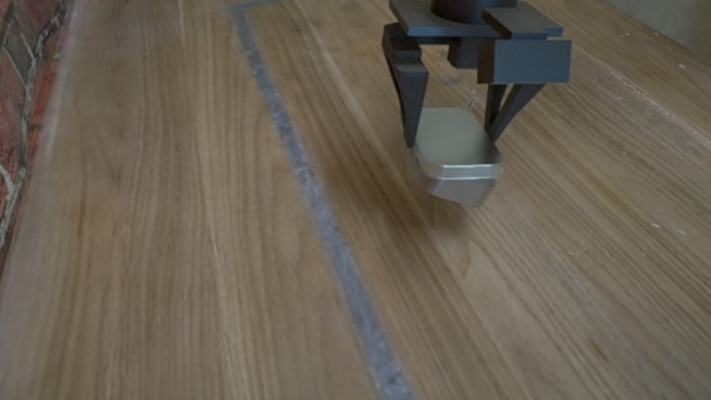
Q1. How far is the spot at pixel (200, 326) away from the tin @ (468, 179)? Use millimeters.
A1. about 221 millimeters

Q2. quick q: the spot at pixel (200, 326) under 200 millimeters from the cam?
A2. no

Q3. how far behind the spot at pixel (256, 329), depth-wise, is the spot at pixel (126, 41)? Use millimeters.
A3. about 365 millimeters

